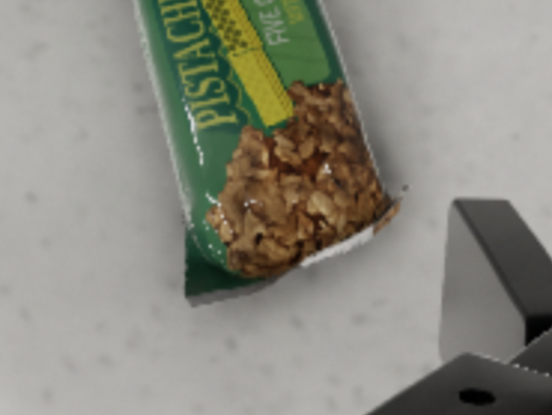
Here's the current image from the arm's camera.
### What depth does the camera see the green packet near (x=261, y=61) at?
Somewhere near 0.35 m.

### how far apart the green packet near (x=261, y=61) and the spot at pixel (x=61, y=43)
Approximately 0.05 m.

### What's the camera's distance to the spot at pixel (x=61, y=43)?
Estimated at 0.37 m.

### distance camera the spot at pixel (x=520, y=46)
About 0.39 m.

### Q: distance between the spot at pixel (x=114, y=341) and the spot at pixel (x=520, y=46)?
I get 0.12 m.

### Estimate depth: the spot at pixel (x=499, y=4).
Maybe 0.39 m.

### Check whether the distance from the camera to the spot at pixel (x=114, y=341) exceeds 0.2 m. (yes/no)
yes

